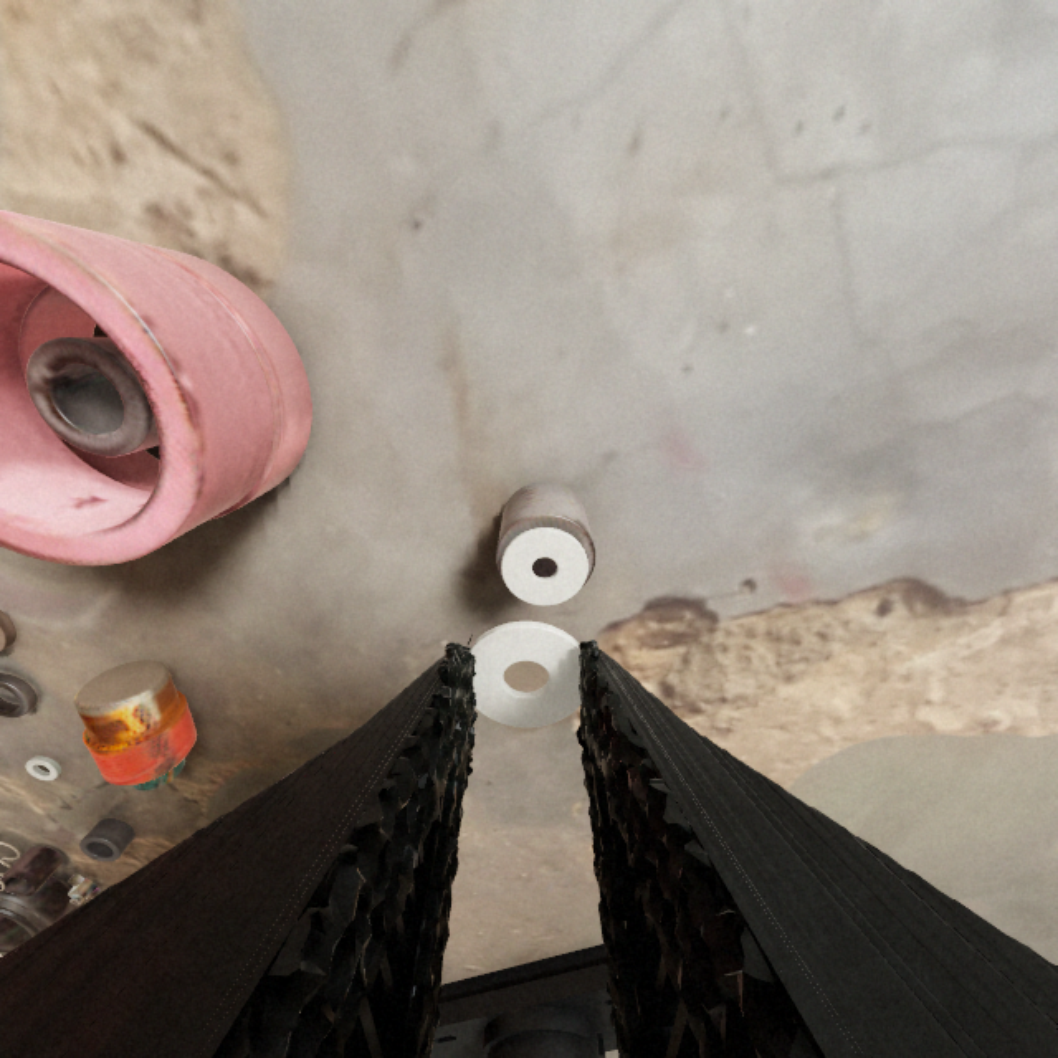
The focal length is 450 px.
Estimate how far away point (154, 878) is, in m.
0.031
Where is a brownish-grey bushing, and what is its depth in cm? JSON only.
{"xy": [523, 516], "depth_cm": 11.9}
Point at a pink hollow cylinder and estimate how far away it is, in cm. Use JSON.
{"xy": [152, 329], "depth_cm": 8.2}
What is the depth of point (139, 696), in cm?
15.7
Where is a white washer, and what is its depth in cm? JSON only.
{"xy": [562, 658], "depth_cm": 8.5}
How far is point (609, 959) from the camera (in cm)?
6.2
